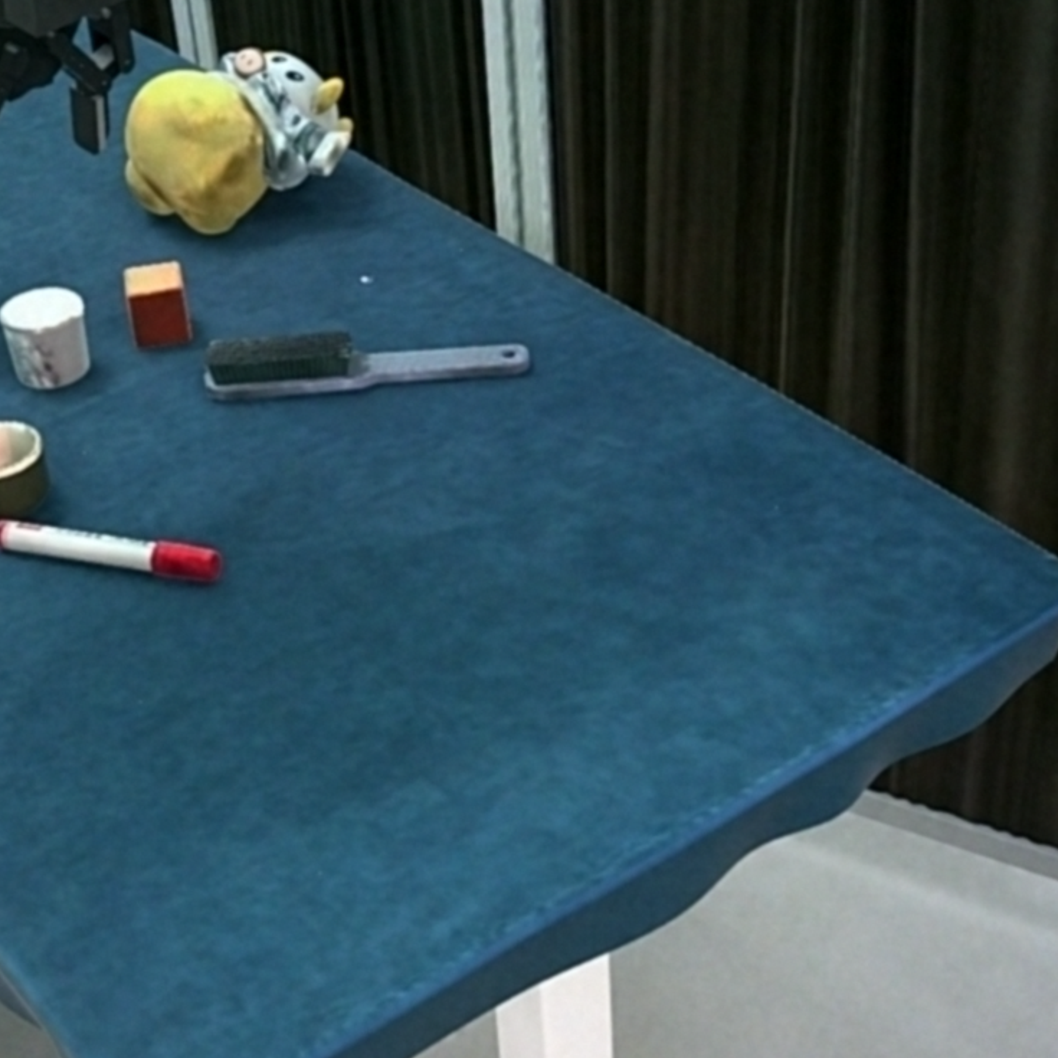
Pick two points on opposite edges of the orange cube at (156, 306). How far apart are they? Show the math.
Physical size ≈ 5.5 cm
Endpoints: (150, 266), (163, 345)
Size in pixels = √((163 - 150)² + (345 - 266)²) = 80 px
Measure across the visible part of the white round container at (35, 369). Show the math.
Physical size ≈ 4.9 cm
Endpoints: (13, 359), (87, 348)
Size in pixels = √((87 - 13)² + (359 - 348)²) = 75 px
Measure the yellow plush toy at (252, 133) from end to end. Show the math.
Physical size ≈ 16.3 cm
Endpoints: (126, 173), (336, 107)
Size in pixels = √((336 - 126)² + (173 - 107)²) = 220 px
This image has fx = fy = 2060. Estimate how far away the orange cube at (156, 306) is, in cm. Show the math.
Distance from the camera = focal length × physical size / size in pixels = 2060 × 5.5 / 80 = 141.6 cm
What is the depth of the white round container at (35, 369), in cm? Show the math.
Distance from the camera = focal length × physical size / size in pixels = 2060 × 4.9 / 75 = 134.6 cm
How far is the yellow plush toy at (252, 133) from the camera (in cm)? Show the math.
Distance from the camera = focal length × physical size / size in pixels = 2060 × 16.3 / 220 = 152.6 cm
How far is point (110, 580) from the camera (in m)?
1.187
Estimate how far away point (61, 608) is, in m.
1.171
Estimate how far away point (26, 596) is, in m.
1.183
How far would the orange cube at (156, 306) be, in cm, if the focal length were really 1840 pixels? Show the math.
Distance from the camera = focal length × physical size / size in pixels = 1840 × 5.5 / 80 = 126.5 cm
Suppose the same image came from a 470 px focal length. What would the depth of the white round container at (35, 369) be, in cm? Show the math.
Distance from the camera = focal length × physical size / size in pixels = 470 × 4.9 / 75 = 30.7 cm
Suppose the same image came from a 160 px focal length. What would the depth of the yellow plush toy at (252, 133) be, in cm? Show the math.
Distance from the camera = focal length × physical size / size in pixels = 160 × 16.3 / 220 = 11.9 cm
